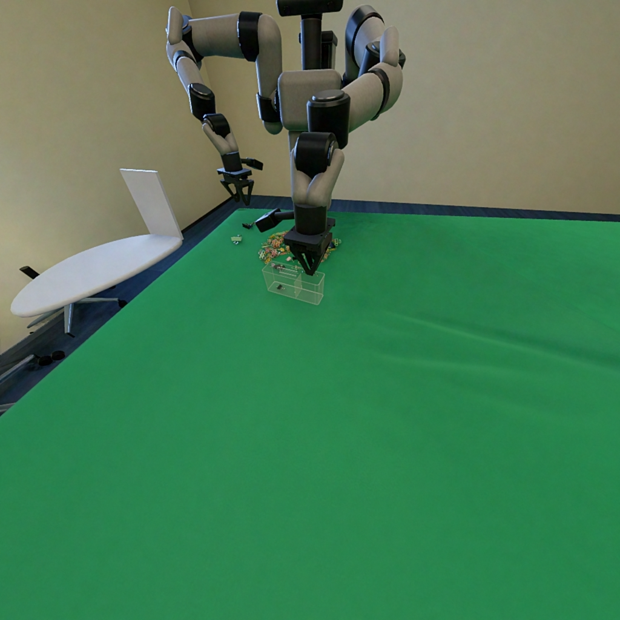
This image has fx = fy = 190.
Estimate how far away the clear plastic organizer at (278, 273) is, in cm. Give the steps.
True size ≈ 14.9 cm
Opposite edges: (263, 274), (323, 289)
Size in pixels = sqrt((323 - 263)^2 + (289 - 274)^2) = 62 px
Distance from the camera = focal length * true size / size in pixels = 190 * 14.9 / 62 = 45.7 cm
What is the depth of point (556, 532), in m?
0.23
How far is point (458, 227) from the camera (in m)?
0.72
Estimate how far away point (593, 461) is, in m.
0.27
